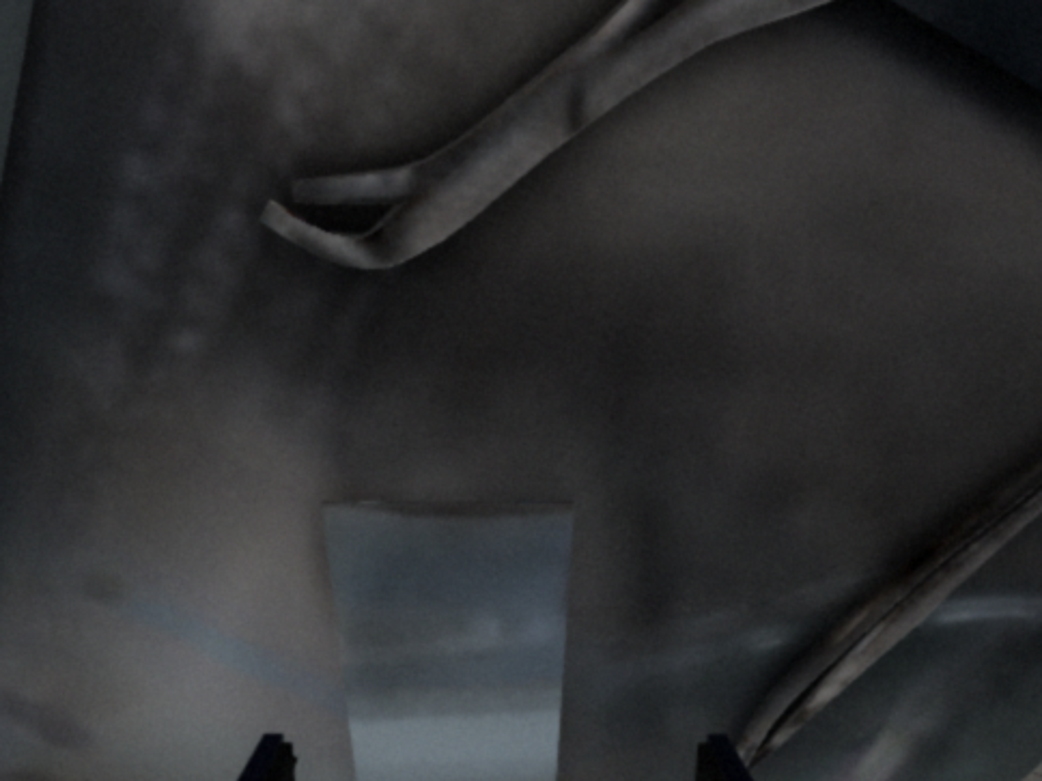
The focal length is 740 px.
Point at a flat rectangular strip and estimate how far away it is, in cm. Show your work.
Pixel: (455, 661)
Edge pixels: (348, 725), (559, 725)
Size in pixels = 559 - 348 = 211 px
Physical size ≈ 5.0 cm
Depth = focal length · physical size / size in pixels = 740 · 5.0 / 211 = 17.5 cm
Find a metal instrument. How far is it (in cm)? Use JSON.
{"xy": [754, 730], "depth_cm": 17.1}
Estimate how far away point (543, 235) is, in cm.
12.1
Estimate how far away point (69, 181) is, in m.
0.117
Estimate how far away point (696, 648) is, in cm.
16.4
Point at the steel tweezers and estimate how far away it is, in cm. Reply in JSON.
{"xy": [868, 648], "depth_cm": 15.8}
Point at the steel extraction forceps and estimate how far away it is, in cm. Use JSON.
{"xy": [459, 190], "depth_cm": 10.8}
